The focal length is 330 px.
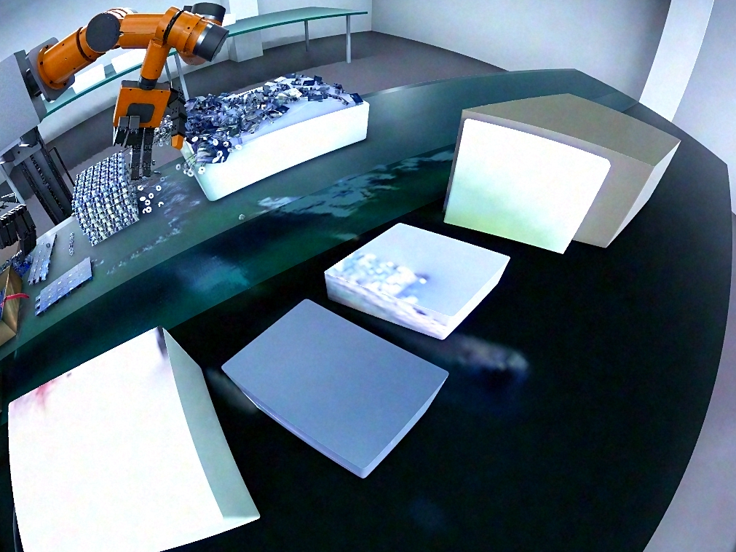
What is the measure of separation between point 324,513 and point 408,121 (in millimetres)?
1127

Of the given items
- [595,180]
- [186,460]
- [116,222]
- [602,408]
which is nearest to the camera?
[186,460]

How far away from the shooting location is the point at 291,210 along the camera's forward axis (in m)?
0.756

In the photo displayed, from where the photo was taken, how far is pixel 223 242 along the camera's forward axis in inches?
27.21

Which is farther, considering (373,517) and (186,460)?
(373,517)

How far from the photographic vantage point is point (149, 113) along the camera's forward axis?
61.1cm

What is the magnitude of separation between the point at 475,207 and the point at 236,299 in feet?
1.707

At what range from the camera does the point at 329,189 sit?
808mm

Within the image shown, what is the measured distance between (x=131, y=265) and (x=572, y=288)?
0.997 metres

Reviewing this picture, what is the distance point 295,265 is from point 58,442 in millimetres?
530

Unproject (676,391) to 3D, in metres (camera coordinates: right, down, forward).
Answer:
(0.647, 0.243, 0.456)

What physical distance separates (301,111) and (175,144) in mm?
331

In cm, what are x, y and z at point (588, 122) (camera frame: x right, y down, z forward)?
(50.7, -35.2, 59.4)

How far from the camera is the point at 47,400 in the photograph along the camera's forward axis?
304 mm

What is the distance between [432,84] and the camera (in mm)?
1346

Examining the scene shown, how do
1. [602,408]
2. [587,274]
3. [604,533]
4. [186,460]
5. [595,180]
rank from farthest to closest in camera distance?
[587,274] > [595,180] > [602,408] > [604,533] > [186,460]

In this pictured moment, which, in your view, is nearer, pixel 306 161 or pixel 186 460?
pixel 186 460

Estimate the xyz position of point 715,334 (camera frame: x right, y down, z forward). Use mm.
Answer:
(926, 157, 529)

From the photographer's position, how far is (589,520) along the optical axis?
0.340 meters

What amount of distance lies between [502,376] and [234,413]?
437 millimetres

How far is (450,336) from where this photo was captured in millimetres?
557

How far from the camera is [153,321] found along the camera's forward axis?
55.9 cm

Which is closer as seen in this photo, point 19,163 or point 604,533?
point 604,533
